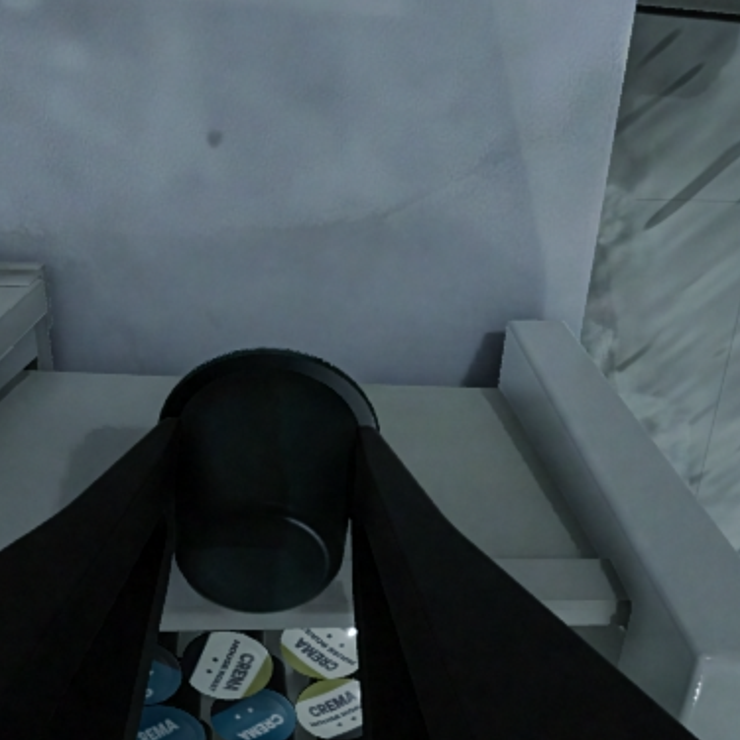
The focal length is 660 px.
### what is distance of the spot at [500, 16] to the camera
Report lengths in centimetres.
23.1 centimetres

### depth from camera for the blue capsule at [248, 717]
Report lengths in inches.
12.9 inches

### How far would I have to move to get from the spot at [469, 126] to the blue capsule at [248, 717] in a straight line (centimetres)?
27.4 centimetres

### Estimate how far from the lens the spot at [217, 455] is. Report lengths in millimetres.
99 millimetres

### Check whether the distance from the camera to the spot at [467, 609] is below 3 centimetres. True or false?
false

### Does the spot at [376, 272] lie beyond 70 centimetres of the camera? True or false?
false

